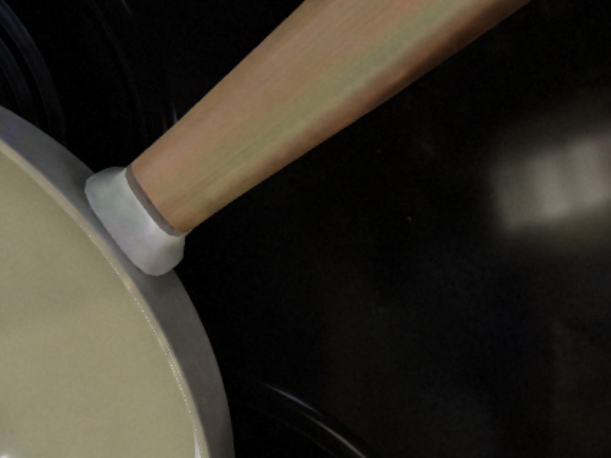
measured depth of the spot at 350,165: 262 mm
the spot at 297,129 distance from the spot at 280,355: 117 mm
shallower of the spot at 280,355 and the spot at 297,129: The spot at 297,129
sensor-to-spot at 412,299 distance: 268 mm
closer one (the spot at 443,53, the spot at 581,55): The spot at 443,53
measured depth of the spot at 230,310: 292 mm
